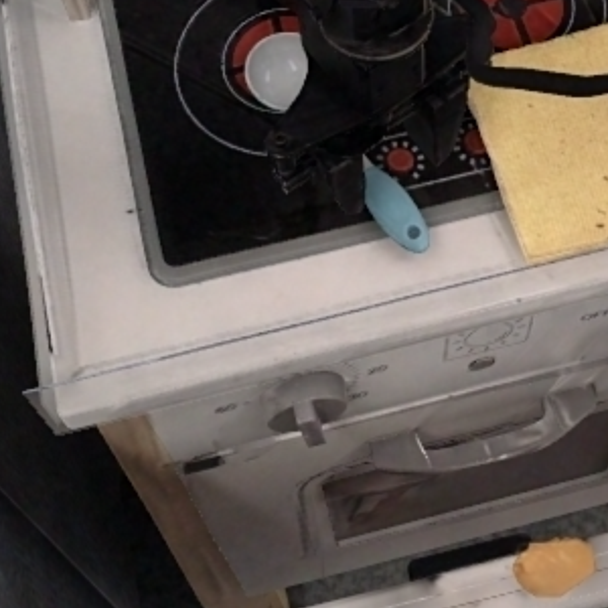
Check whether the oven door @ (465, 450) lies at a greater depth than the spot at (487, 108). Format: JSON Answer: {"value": true}
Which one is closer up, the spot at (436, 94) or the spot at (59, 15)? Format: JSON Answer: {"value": "spot at (436, 94)"}
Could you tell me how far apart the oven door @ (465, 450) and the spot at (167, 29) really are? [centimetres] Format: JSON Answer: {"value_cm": 26.8}
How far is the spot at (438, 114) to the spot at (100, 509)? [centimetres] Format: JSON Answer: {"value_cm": 65.3}
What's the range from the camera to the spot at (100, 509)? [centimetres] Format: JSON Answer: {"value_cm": 107.9}
